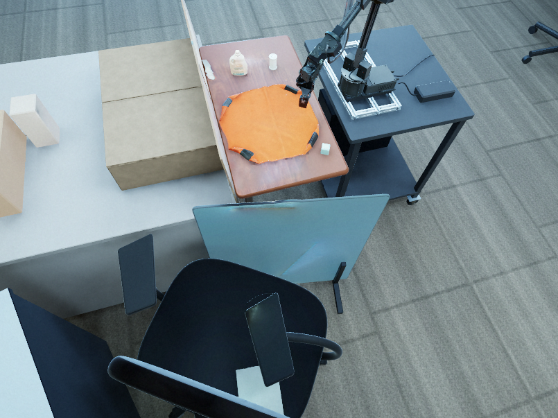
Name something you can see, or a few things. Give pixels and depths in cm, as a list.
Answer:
- orange cloth (277,114): 125.6 cm
- upright brown cardboard (211,117): 103.5 cm

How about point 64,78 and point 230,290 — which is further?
point 64,78

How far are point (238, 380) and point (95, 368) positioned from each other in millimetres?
544

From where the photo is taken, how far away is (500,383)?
159.2cm

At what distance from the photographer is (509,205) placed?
1.992m

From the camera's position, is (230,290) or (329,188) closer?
(230,290)

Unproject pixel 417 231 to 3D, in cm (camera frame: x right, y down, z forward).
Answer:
(69.6, 10.5, 191.2)

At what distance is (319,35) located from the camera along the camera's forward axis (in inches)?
102.47

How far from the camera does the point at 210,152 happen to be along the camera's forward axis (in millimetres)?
1188

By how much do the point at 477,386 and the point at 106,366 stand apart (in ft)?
4.726

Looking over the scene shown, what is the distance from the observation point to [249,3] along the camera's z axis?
9.033 feet

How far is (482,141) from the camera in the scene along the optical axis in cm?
219.2

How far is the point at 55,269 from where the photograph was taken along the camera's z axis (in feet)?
4.155

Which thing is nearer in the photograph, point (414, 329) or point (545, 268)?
point (414, 329)

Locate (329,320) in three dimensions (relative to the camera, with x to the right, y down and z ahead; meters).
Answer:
(0.224, 0.479, 1.704)

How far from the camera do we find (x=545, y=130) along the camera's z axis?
88.31 inches

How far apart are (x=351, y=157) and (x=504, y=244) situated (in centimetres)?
104.5

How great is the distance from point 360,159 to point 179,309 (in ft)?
3.837
